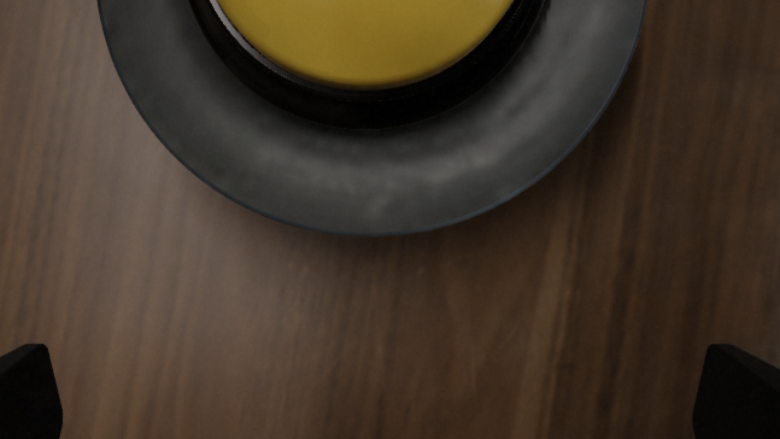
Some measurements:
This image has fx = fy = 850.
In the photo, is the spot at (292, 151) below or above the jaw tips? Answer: Above.
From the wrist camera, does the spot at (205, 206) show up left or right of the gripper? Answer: Left.
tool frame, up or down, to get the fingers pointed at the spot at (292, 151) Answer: Down.
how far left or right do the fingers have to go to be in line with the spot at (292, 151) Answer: Left: 20 mm.
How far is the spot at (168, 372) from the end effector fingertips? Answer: About 156 mm.
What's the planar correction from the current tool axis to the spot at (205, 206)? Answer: Left: 50 mm; down: 49 mm.
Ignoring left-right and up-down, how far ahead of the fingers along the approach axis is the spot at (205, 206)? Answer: About 134 mm.
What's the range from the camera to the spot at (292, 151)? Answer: About 209 mm.
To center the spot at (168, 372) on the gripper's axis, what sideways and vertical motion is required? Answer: Left: 61 mm; down: 93 mm.
